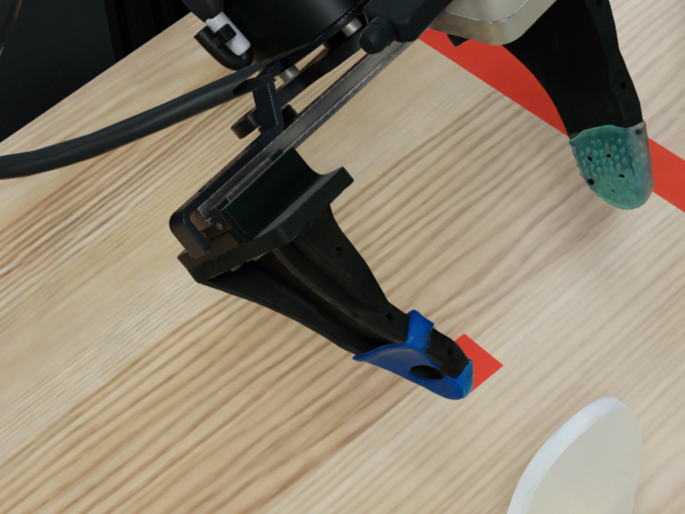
<question>Tell me how far into the scene the spot at pixel (176, 62) sits, measured from the camera. Give it in millimetres.</question>
<answer>The picture puts the spot at pixel (176, 62) at a depth of 839mm.</answer>
<question>Depth-wise, which is further back, the spot at pixel (209, 422) or the spot at pixel (571, 486)?</question>
<answer>Between the spot at pixel (209, 422) and the spot at pixel (571, 486), the object deeper in the scene is the spot at pixel (209, 422).</answer>
<question>How far is the spot at pixel (217, 378) from where the picture was taken? Give it in millimetres.</question>
<answer>The distance from the camera to the spot at pixel (217, 378) is 736mm.</answer>
<question>From the spot at pixel (209, 422), how far is the spot at pixel (176, 62)? Give it in millimetres.</question>
<answer>distance from the spot at pixel (209, 422) to the spot at pixel (176, 62) is roughly 179mm</answer>
<question>Tell me the distance between the camera and the spot at pixel (648, 466). Give it in millimetres.</question>
<answer>In this image, the depth of the spot at pixel (648, 466) is roughly 700mm.</answer>
<question>How far is the spot at pixel (40, 476) from where the picture was taken? Give it in millimetres.</question>
<answer>The spot at pixel (40, 476) lies at roughly 713mm from the camera.</answer>
<question>What's the straight distance from the spot at pixel (217, 378) over to the spot at pixel (40, 476)? Give it in millimetres.</question>
<answer>The spot at pixel (217, 378) and the spot at pixel (40, 476) sit about 71mm from each other.</answer>
